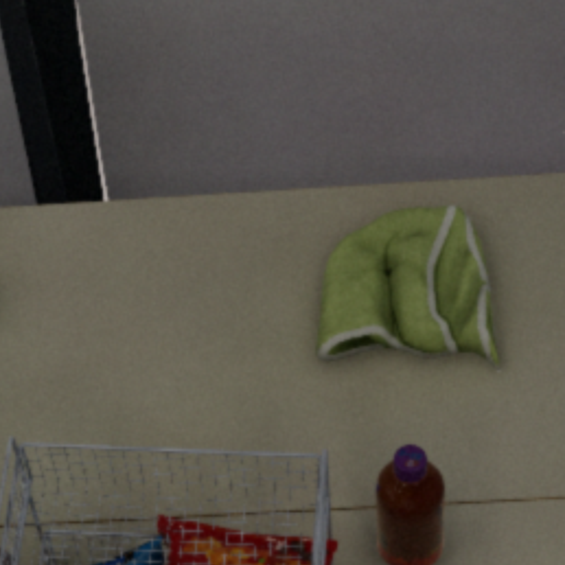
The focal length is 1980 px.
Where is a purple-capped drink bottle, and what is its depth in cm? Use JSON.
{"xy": [423, 513], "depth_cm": 174.6}
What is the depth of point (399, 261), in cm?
201.1
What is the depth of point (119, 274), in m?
2.082
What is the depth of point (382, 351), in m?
1.990
